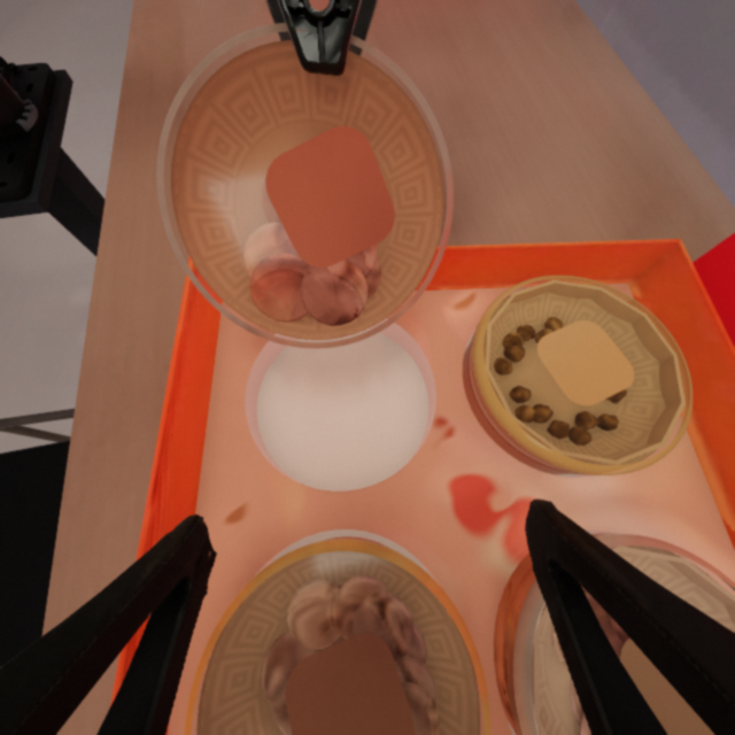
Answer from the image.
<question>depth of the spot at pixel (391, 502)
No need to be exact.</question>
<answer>about 7 inches</answer>
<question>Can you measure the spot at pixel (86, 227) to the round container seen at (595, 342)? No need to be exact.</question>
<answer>about 23 inches</answer>
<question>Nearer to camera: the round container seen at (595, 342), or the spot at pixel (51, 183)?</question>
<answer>the round container seen at (595, 342)</answer>
